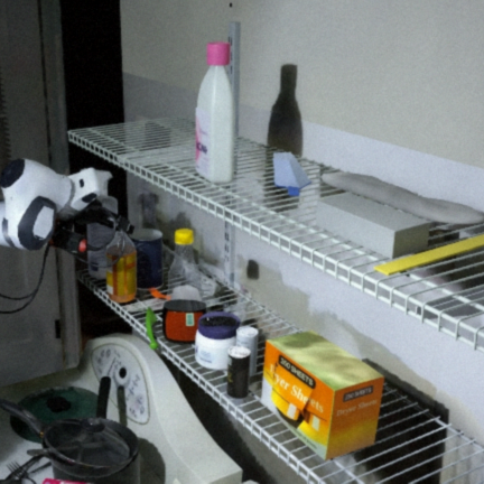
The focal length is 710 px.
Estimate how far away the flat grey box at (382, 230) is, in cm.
104.1
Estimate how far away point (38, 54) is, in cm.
275.7
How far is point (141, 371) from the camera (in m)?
1.757
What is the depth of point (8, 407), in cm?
155.6
